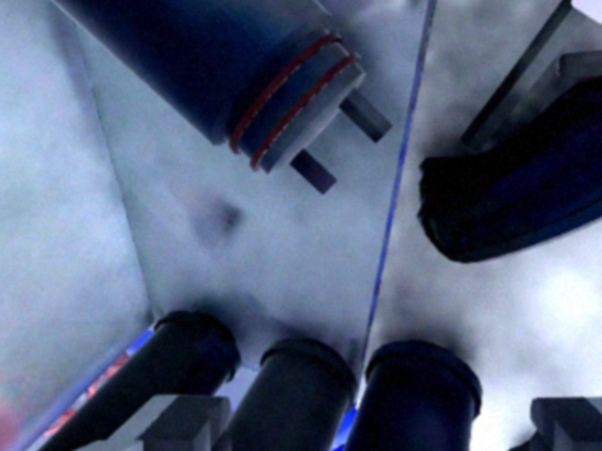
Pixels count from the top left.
Measured point to point, the small black hank near [557, 175] and the dark cylinder near [252, 23] are 2.6 in apart.
The camera is separated from the spot at [461, 412] by 5.1 in.
The spot at [291, 180] is at a depth of 5.4 in.
The spot at [461, 412] and the spot at [491, 121] are 4.0 in apart.
The distance from the camera to the spot at [201, 130] comes out to 3.5 in.
Measured in 3D, the distance from the spot at [291, 180] to the spot at [485, 166] is 2.7 in.
